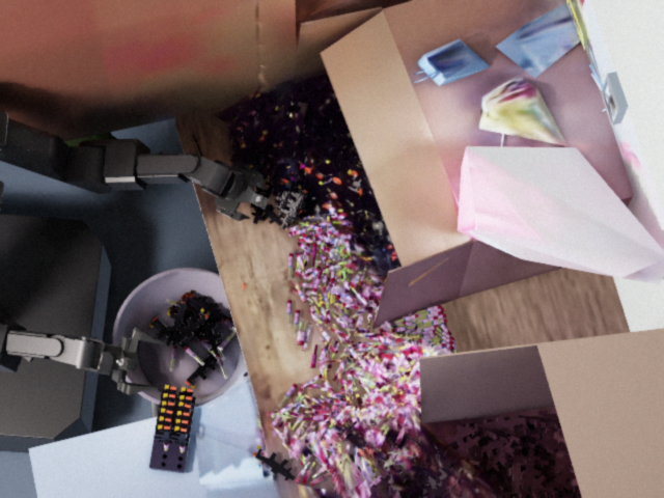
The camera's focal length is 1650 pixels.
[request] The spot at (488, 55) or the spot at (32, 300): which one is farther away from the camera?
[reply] It would be the spot at (32, 300).
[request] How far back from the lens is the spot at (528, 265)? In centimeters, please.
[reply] Close to 381 centimetres.
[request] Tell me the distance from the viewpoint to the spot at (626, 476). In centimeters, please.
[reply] Estimated at 314 centimetres.
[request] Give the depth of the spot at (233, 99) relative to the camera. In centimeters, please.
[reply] The depth is 403 centimetres.
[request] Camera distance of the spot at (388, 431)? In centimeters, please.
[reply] Roughly 371 centimetres from the viewpoint.
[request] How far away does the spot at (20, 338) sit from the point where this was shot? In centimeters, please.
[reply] I'd say 374 centimetres.
